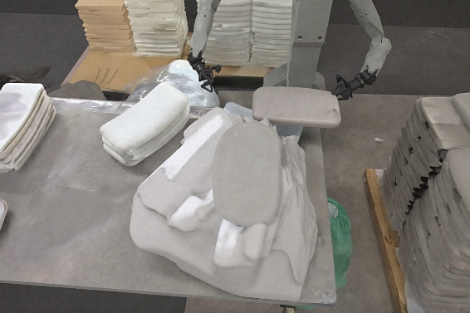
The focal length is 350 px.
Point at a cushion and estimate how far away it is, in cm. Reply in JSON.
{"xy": [289, 111], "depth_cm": 174.4}
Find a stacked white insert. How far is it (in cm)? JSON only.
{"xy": [146, 121], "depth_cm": 174.3}
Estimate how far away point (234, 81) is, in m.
3.32
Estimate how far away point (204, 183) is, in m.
1.32
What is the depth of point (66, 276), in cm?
137.6
